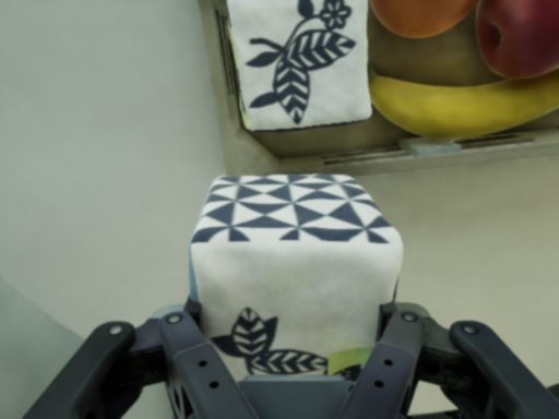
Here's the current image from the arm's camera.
Query: How far away from the viewer does the surface at <514, 96> sit? In meters, please.
Result: 0.266
Query: is the surface at <321, 133> further away than 0.5 m from cam
Write 1 for yes and 0 for no.
Result: 0
Query: how much deeper in the frame is the surface at <288, 292> than the surface at <294, 408>
In meters, please.
Result: 0.042
Query: Which is farther out, the surface at <125, 81> or the surface at <161, 289>?
Result: surface at <161, 289>
